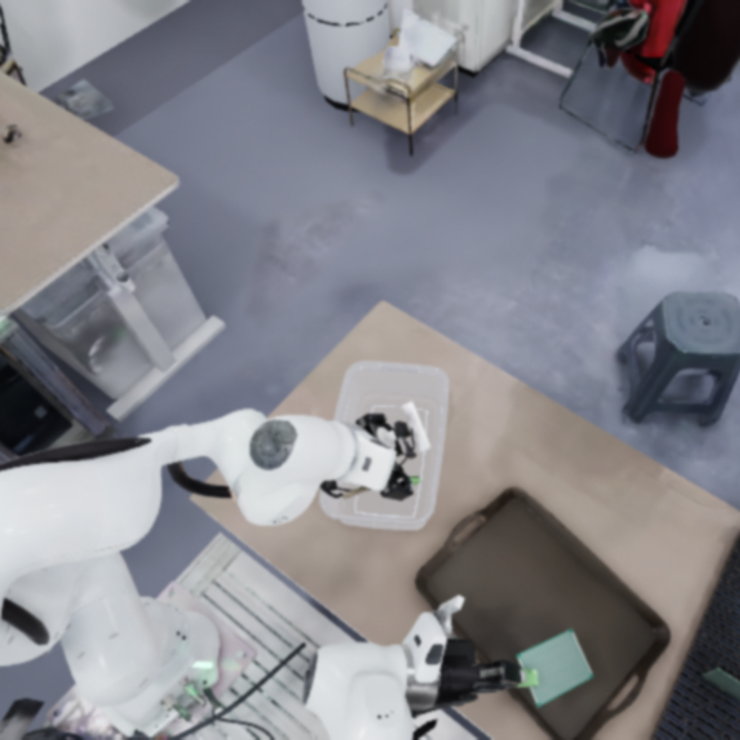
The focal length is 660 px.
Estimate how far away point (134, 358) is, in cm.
232.4
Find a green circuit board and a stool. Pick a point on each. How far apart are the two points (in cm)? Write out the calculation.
Green circuit board: pixel (569, 662), depth ≈ 106.5 cm
Stool: pixel (700, 346), depth ≈ 203.7 cm
Gap across the image ≈ 78.7 cm
Depth gap = 203.7 − 106.5 = 97.2 cm
Distance = √(gap across the image² + depth gap²) = √(78.7² + 97.2²) = 125.1 cm
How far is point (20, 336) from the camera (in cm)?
172.0
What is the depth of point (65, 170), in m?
1.91
